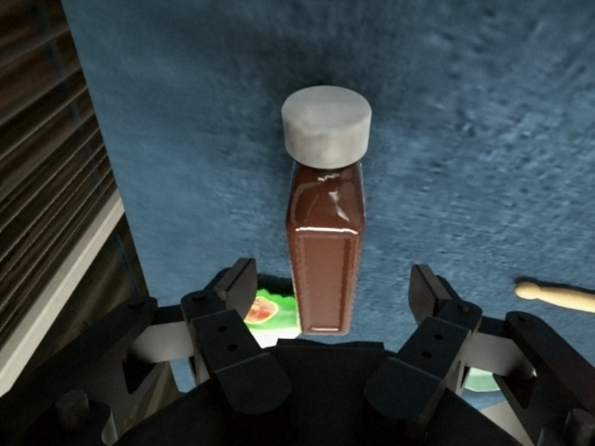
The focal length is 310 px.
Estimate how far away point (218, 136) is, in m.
0.17
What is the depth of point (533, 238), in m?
0.24
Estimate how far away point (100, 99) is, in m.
0.16
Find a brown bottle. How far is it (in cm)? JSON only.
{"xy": [322, 196], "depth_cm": 13.8}
